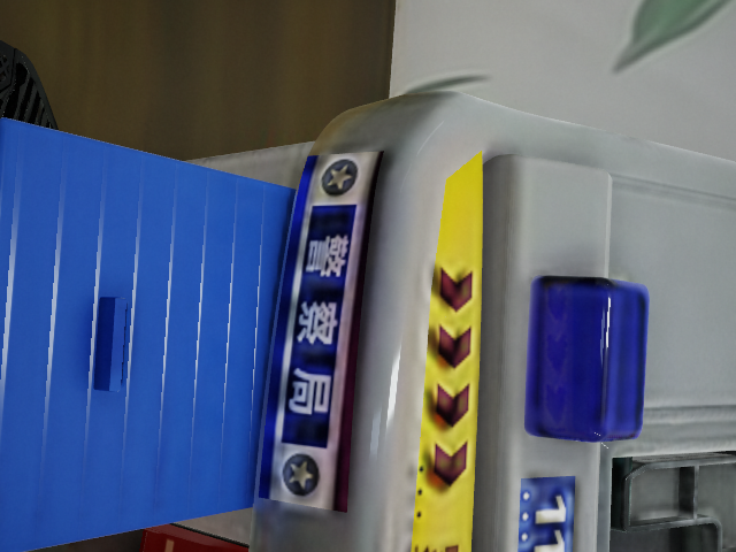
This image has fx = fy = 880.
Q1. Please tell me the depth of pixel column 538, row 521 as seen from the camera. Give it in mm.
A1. The depth is 156 mm.

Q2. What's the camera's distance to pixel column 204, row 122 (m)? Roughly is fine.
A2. 0.28 m, roughly.

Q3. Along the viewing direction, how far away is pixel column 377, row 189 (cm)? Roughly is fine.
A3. 14 cm from the camera.

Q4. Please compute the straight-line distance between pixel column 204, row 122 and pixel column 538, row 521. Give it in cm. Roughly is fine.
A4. About 17 cm.

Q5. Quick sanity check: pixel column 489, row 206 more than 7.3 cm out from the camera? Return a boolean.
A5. True

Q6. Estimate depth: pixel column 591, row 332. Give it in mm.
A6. About 148 mm from the camera.

